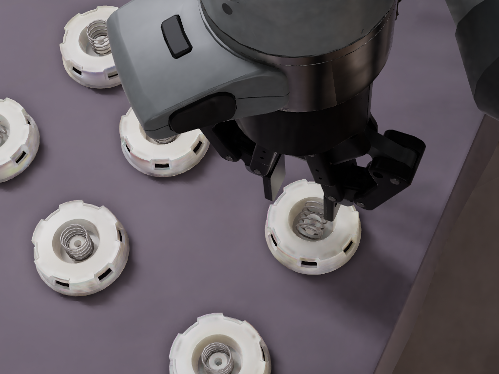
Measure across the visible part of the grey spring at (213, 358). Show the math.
Physical span ≈ 2.0 cm
Edge pixels: (201, 358), (232, 358)
Span in pixels = 232 − 201 = 31 px
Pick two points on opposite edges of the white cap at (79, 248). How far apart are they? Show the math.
Physical span ≈ 6.6 cm
Edge pixels: (41, 278), (117, 219)
Span in pixels = √((117 − 41)² + (278 − 219)²) = 96 px
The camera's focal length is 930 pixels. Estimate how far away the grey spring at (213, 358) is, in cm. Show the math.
Distance = focal length × physical span / span in pixels = 930 × 2.0 / 31 = 60.0 cm
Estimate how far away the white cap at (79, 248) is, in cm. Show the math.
Distance = focal length × physical span / span in pixels = 930 × 6.6 / 96 = 63.9 cm
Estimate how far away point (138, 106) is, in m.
0.408
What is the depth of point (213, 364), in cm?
58.6
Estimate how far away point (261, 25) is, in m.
0.373
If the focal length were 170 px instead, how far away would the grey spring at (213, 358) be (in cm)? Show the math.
Distance = focal length × physical span / span in pixels = 170 × 2.0 / 31 = 11.0 cm
